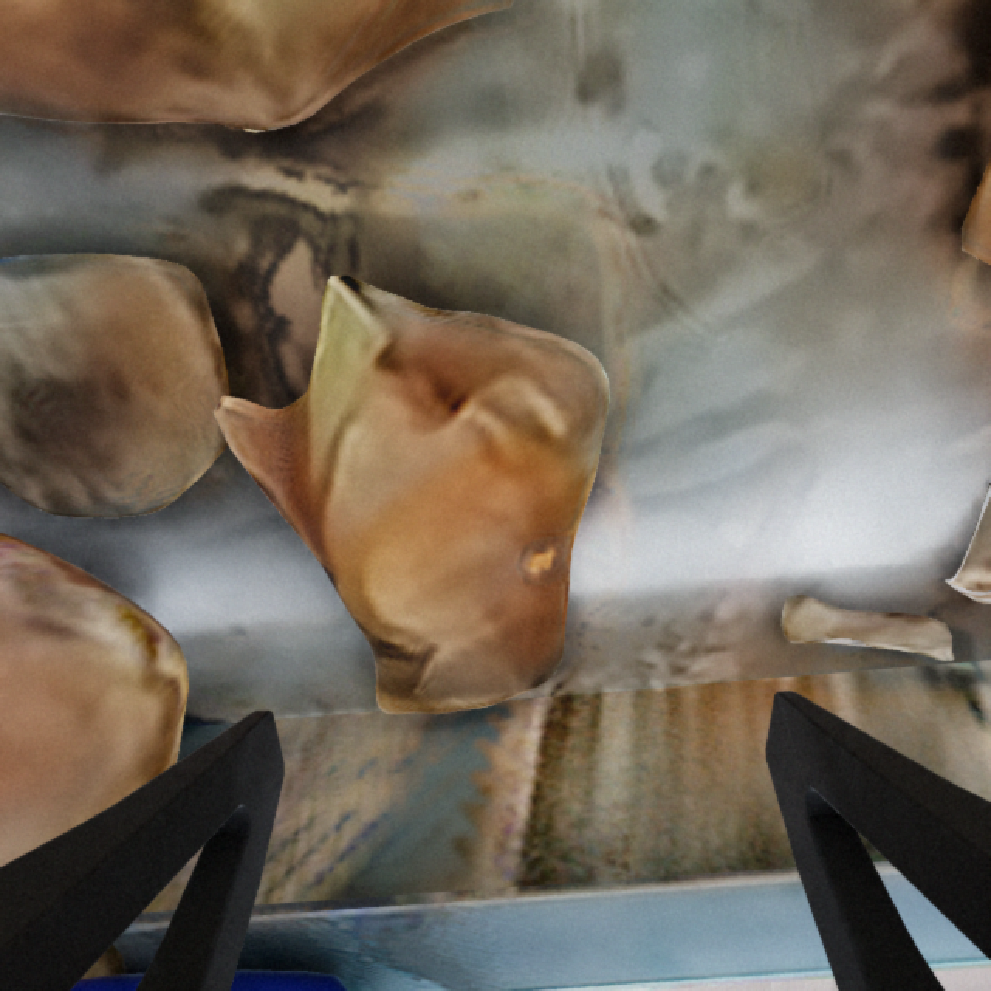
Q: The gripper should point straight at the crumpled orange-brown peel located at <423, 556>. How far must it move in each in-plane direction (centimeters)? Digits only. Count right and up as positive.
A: [-2.3, 0.3]
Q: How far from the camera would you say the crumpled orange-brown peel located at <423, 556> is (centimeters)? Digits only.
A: 16.1
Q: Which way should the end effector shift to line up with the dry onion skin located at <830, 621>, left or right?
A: right
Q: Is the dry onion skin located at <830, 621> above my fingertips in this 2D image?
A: yes
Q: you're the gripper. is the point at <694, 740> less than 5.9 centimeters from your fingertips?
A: no
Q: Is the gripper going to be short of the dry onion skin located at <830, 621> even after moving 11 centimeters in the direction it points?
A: no
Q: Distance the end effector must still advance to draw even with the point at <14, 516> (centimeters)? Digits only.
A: 7.5
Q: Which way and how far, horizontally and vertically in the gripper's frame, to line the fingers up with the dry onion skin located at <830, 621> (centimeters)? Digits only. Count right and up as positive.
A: [8.9, -2.6]
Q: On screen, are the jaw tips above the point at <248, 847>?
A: yes
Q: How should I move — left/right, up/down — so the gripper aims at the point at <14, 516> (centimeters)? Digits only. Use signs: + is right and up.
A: [-13.7, 0.3]
